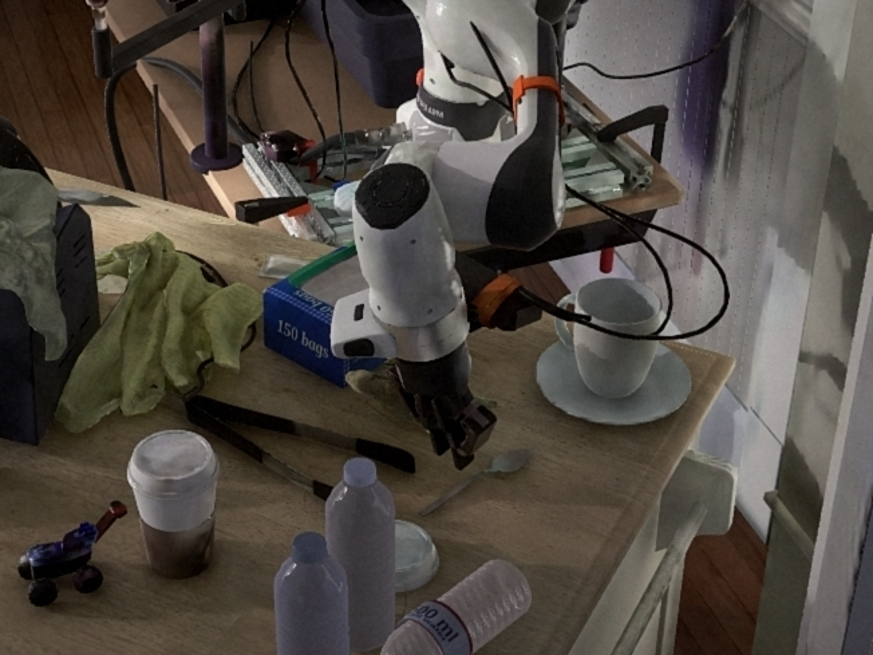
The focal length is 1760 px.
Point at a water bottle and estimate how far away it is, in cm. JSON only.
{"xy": [308, 599], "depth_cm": 146.4}
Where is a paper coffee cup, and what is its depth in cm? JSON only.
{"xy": [166, 544], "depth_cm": 169.1}
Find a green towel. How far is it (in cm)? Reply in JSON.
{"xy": [162, 310], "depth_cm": 199.9}
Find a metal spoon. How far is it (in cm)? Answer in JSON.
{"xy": [518, 457], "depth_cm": 186.8}
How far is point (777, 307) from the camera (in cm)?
293.2
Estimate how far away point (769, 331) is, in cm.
297.3
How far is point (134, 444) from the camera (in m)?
1.90
